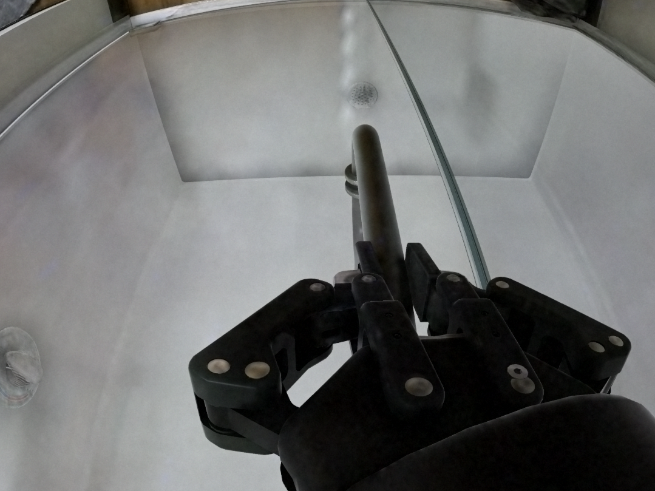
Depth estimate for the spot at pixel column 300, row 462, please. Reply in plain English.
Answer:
The spot at pixel column 300, row 462 is at a depth of 6.2 cm.
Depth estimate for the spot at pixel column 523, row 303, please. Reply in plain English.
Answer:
The spot at pixel column 523, row 303 is at a depth of 11.3 cm.
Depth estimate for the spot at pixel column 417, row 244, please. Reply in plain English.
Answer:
The spot at pixel column 417, row 244 is at a depth of 16.5 cm.
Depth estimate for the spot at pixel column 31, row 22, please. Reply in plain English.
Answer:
The spot at pixel column 31, row 22 is at a depth of 52.0 cm.
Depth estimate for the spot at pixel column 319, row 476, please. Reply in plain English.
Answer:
The spot at pixel column 319, row 476 is at a depth of 5.8 cm.
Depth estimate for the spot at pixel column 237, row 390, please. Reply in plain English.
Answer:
The spot at pixel column 237, row 390 is at a depth of 7.8 cm.
